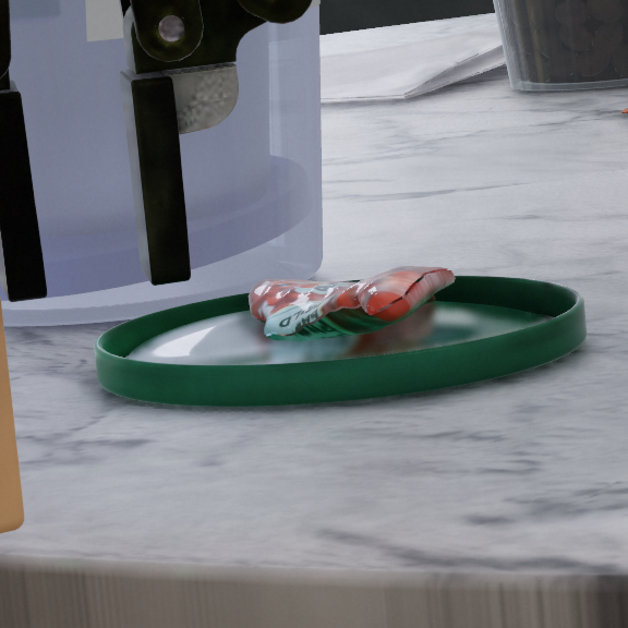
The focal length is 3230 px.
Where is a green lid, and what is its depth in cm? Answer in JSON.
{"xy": [232, 370], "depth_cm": 53.6}
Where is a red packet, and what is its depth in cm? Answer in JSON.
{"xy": [279, 305], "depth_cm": 57.6}
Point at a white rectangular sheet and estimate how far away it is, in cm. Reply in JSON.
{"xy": [408, 65], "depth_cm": 107.7}
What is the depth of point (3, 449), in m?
0.351
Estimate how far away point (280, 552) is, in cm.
43.5
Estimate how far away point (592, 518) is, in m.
0.436
